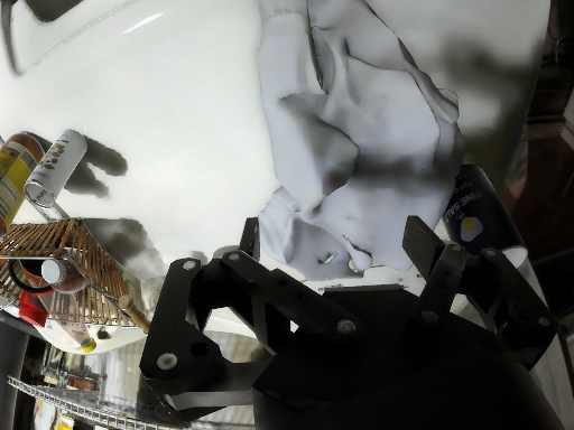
The gray cloth located at (344, 158) sits 8.9 inches from the camera.
From the viewpoint of this photo, pixel (233, 323) is 18.8 inches away.
Between the small white can located at (49, 169) and pixel (84, 241), the nearer to the camera turns out to be the small white can located at (49, 169).
